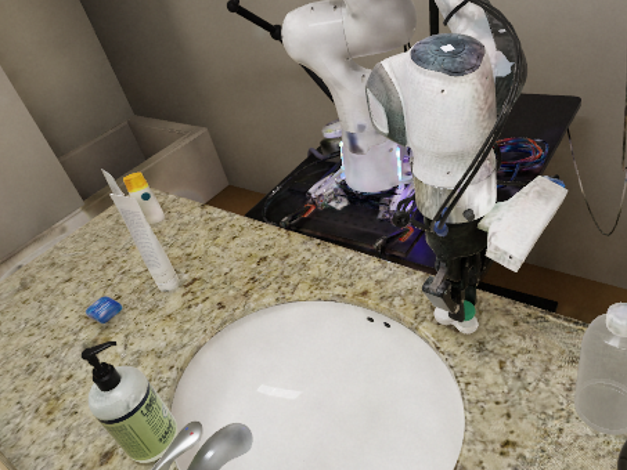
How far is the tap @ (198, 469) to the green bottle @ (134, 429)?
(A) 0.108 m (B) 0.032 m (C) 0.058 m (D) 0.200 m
(A)
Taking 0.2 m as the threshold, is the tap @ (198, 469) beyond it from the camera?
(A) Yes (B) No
(A)
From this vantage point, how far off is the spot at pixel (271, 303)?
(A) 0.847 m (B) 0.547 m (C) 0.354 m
(A)
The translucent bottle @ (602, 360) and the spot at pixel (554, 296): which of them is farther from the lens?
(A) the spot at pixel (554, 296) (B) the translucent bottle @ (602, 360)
(A)
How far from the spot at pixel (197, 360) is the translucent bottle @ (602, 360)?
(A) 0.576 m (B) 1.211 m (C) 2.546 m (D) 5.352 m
(A)
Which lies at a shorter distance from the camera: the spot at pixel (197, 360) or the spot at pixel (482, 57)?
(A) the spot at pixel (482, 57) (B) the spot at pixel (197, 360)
(A)
